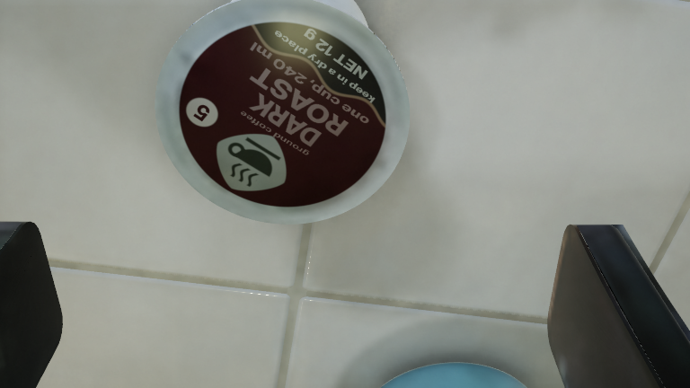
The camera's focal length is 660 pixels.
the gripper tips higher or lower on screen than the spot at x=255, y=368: higher
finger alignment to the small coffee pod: 0.2 centimetres to the right and 1.3 centimetres up
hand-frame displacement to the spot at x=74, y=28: 6.2 centimetres to the left, 0.9 centimetres up and 7.9 centimetres forward
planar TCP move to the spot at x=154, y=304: 5.7 centimetres to the left and 8.5 centimetres down
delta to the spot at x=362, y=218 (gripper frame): 1.2 centimetres to the right, 5.0 centimetres down and 8.1 centimetres forward
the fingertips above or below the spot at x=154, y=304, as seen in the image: above
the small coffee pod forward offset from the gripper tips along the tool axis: 3.3 centimetres
